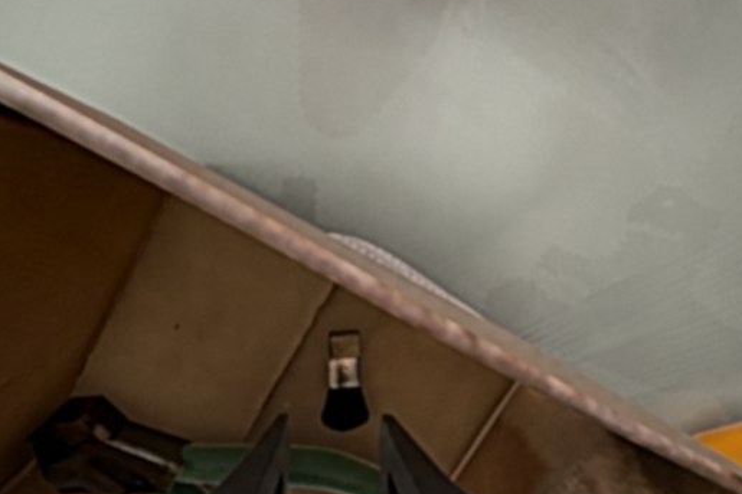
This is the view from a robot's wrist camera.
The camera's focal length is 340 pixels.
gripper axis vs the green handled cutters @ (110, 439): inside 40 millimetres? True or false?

False

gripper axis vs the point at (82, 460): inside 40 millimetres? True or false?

False

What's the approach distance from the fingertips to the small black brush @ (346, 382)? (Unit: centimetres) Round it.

Still 3 centimetres.

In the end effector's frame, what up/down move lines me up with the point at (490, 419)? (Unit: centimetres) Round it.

Move the gripper 3 centimetres down.

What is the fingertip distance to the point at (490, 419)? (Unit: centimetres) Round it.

My estimate: 8 centimetres.

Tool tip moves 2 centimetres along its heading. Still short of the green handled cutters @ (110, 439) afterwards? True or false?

False

